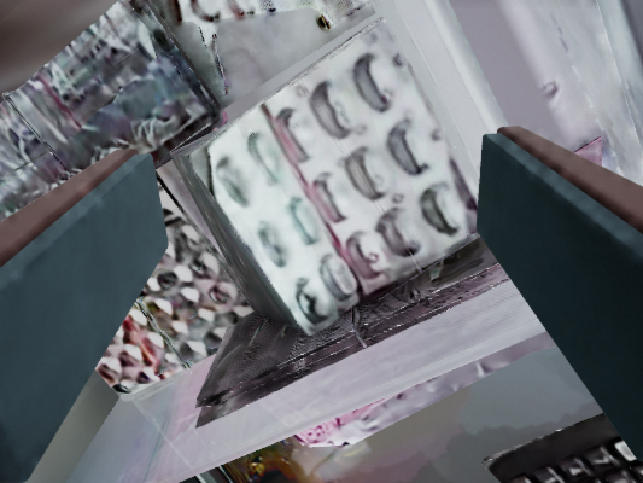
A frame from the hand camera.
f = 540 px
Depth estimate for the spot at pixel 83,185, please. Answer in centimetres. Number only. 8.0
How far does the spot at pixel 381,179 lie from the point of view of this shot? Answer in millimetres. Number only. 174
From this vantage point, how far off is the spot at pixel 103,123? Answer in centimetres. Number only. 20.7
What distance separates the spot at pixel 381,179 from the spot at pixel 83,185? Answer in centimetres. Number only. 11.0
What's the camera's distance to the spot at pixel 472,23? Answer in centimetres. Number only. 20.2
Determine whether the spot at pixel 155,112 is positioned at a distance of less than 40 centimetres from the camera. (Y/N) Y
